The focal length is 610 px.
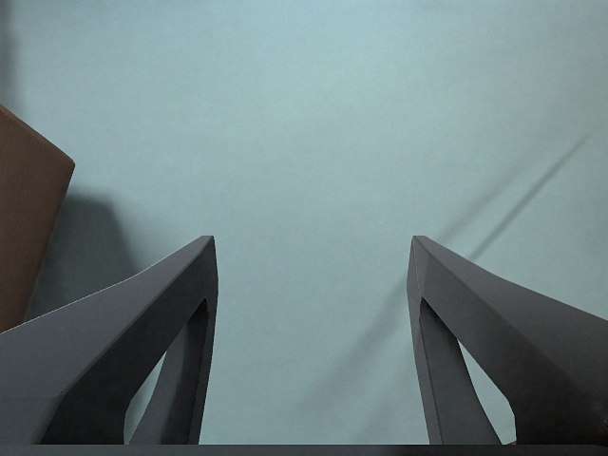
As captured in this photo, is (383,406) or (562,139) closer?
(383,406)

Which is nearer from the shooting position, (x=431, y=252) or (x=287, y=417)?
(x=431, y=252)

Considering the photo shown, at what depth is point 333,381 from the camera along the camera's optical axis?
0.416m

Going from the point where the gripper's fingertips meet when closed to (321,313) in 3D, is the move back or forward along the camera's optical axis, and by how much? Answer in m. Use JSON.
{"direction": "forward", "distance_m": 0.293}

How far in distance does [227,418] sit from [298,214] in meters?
0.149

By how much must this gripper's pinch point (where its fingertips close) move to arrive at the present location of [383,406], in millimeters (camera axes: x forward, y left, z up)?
(281, -52, -114)

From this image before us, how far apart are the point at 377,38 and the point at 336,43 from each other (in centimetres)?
3.2

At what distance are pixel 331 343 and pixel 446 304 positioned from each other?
32.8 centimetres

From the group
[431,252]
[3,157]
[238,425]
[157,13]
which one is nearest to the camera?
[431,252]

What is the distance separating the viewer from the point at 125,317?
7.6 centimetres

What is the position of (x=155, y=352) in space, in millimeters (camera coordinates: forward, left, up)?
(84, 21, -17)

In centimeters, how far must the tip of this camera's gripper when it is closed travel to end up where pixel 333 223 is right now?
30.6

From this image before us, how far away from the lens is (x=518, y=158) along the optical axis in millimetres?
446

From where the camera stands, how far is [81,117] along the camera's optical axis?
45.2cm

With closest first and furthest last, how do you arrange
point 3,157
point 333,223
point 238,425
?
point 3,157
point 238,425
point 333,223

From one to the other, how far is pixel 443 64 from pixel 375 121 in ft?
0.228

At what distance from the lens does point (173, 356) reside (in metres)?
0.115

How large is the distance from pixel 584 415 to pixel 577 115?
447 mm

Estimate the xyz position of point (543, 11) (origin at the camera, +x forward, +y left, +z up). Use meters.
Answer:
(0.469, -0.185, 0.167)

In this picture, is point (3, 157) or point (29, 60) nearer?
point (3, 157)

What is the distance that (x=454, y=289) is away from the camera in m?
0.095

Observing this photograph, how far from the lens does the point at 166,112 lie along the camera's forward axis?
1.486 feet

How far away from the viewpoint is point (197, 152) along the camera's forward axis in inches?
17.59

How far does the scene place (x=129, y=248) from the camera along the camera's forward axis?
17.05 inches

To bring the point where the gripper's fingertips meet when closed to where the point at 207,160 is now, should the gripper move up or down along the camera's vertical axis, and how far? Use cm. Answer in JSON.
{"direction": "up", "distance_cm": 5.7}

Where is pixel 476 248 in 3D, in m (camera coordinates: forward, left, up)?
(0.433, -0.123, -0.015)

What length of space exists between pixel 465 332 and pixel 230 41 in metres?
0.414
